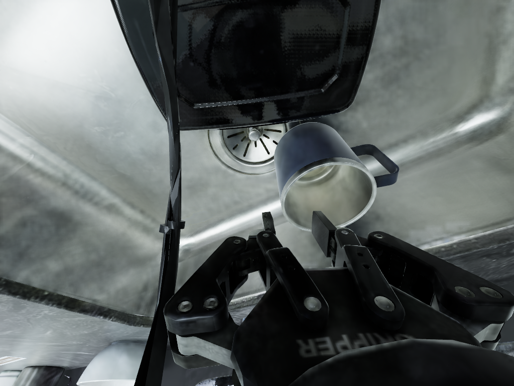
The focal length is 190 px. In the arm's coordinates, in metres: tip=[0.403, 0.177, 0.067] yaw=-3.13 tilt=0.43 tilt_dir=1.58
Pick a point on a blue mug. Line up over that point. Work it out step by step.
Blue mug: at (320, 177)
Spot straight below the gripper: (280, 174)
Gap right in the picture ~ 0.063 m
Gap up in the picture ~ -0.032 m
Picture right, in the arm's axes = (cos(yaw), sin(yaw)) = (cos(-3.13), sin(-3.13)) = (-1.000, -0.012)
Picture up, in the arm's axes = (-sin(yaw), cos(yaw)) = (0.012, -1.000)
Move = gap right * picture right + gap up * picture up = 0.063 * (-1.000, -0.012) + (-0.032) * (0.012, -1.000) = (-0.063, 0.031) m
Goal = tip + move = (0.403, 0.177) + (-0.063, 0.031) = (0.340, 0.208) m
Length of the move = sqrt((-0.063)**2 + 0.031**2) = 0.070 m
Lined up to begin with (within 0.02 m)? 0.070 >= 0.02, so no
